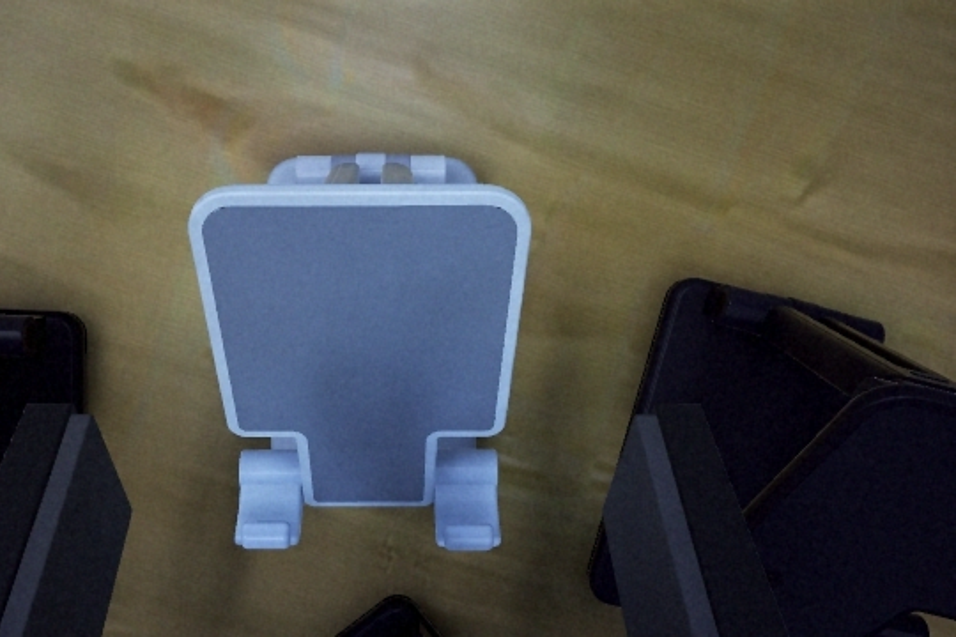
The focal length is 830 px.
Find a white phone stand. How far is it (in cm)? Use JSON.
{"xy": [370, 282], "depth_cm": 16.4}
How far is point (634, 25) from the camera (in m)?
0.262
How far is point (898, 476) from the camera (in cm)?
16.4
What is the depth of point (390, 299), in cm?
16.7
